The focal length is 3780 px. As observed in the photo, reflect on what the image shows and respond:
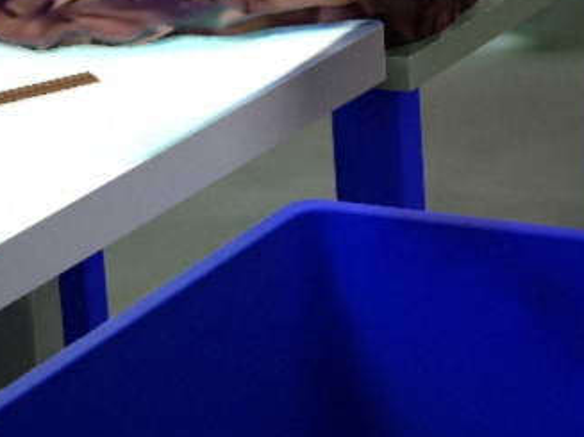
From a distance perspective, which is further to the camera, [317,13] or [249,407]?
[317,13]

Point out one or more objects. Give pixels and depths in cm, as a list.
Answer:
- crumpled brown fabric [49, 15]: 266.1 cm

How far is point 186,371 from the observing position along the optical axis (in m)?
2.372

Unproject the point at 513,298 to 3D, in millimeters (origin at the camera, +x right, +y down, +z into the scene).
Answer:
(143, 52, 2443)

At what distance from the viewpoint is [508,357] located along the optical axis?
2458 mm

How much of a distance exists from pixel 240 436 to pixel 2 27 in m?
0.399

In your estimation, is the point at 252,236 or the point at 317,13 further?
the point at 317,13

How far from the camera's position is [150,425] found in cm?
233.9

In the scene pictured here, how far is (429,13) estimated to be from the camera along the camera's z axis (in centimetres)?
269.0

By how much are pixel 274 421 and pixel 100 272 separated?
0.987 metres

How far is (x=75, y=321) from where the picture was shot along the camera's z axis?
3.449 m

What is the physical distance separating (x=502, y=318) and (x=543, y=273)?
0.046 meters

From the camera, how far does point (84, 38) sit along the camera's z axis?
8.675 feet

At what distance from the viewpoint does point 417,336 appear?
2487 millimetres

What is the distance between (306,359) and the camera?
251.2 centimetres

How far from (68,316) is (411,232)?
40.48 inches

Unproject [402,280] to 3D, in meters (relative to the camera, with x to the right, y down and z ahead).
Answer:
(0.073, 0.041, 2.480)
